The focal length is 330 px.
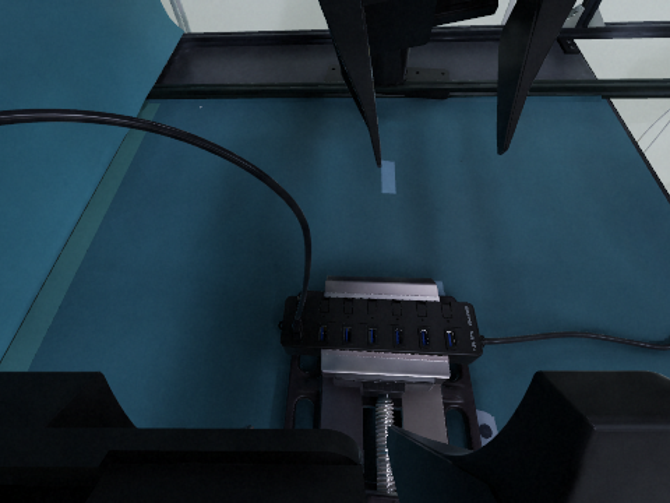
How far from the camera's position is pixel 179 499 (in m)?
0.03

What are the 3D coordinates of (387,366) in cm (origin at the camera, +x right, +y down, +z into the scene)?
(4.0, 9.1, 26.4)

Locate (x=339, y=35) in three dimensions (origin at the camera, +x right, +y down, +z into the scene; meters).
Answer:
(0.001, -0.112, 0.172)

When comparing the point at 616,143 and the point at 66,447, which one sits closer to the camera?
the point at 66,447

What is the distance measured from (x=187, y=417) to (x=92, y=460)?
0.31 meters

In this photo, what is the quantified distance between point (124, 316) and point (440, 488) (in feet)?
1.18

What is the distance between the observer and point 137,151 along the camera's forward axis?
48.0cm

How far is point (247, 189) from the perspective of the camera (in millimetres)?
439

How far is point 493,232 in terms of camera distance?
1.315 feet

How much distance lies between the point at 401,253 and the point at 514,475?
1.086 feet

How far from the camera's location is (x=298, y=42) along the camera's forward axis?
2.080 ft

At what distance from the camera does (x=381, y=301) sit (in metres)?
0.29

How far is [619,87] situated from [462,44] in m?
0.26

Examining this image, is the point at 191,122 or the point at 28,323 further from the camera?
the point at 191,122

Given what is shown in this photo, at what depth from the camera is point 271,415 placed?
295 mm

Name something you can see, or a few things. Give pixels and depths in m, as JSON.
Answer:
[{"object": "black usb hub", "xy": [348, 324], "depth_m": 0.280}]

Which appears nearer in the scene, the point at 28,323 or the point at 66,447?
the point at 66,447

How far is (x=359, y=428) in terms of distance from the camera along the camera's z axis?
0.864ft
